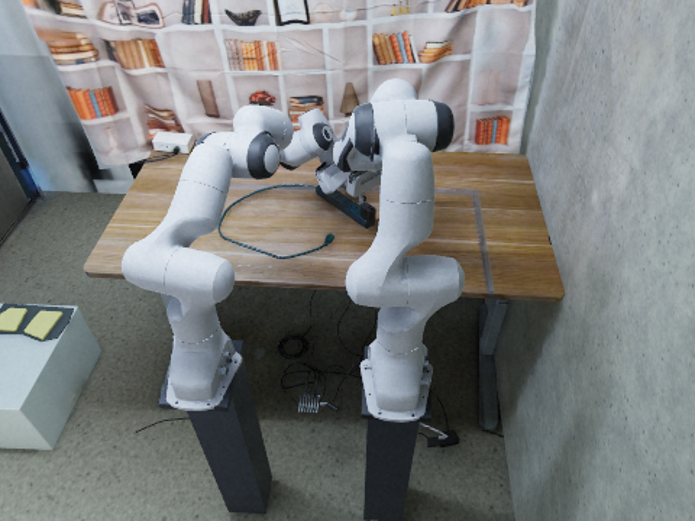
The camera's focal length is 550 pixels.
The distance from the camera to the dark green power strip at x=342, y=203 comes out to 188 centimetres.
The white rectangular box at x=36, y=378 has a depth from the camera of 208 centimetres.
Of the surface at x=550, y=374 and the surface at x=146, y=164, nearest the camera position is the surface at x=550, y=374.
